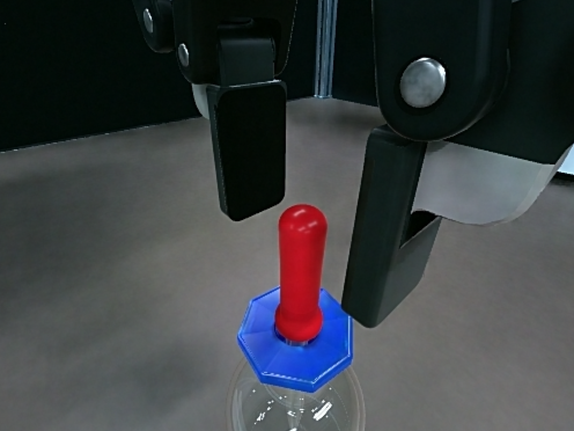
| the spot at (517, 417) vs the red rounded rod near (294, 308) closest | The red rounded rod near (294, 308). |
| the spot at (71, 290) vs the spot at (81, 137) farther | The spot at (81, 137). |
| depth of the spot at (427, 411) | 16.6cm. |
